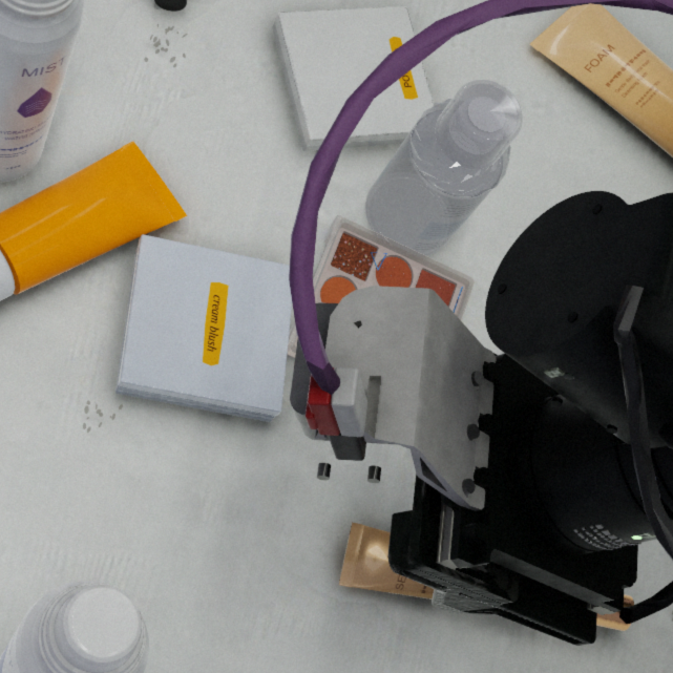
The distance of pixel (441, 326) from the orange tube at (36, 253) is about 22 centimetres.
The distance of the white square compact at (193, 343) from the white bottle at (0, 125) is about 12 centimetres.
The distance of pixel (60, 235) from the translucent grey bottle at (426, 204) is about 16 centimetres.
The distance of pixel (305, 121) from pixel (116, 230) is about 11 centimetres.
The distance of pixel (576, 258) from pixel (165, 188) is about 31 centimetres.
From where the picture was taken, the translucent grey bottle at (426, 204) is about 75 centimetres away.
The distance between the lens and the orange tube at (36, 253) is 71 centimetres.
